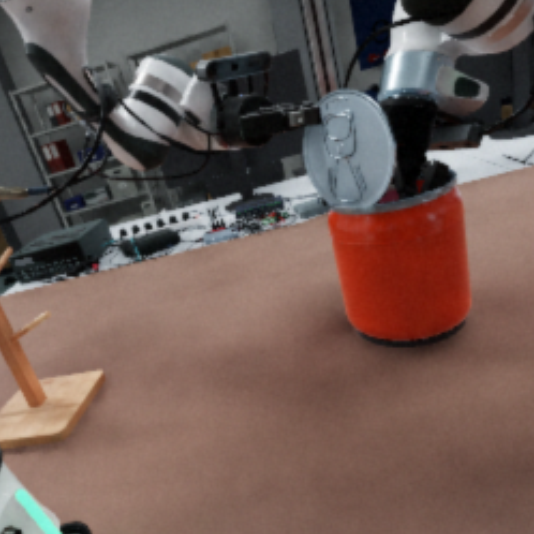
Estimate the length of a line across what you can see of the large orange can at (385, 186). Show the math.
True size ≈ 33.8 cm
Endpoints: (359, 92), (429, 344)
Apparent size = √((429 - 359)² + (344 - 92)²) = 262 px
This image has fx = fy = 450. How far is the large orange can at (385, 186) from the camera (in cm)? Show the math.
Depth = focal length · true size / apparent size = 450 · 33.8 / 262 = 58.1 cm
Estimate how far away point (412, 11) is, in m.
0.49
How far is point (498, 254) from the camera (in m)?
0.80
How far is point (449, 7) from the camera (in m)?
0.46
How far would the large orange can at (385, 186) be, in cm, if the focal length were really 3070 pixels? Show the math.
Depth = focal length · true size / apparent size = 3070 · 33.8 / 262 = 396.1 cm
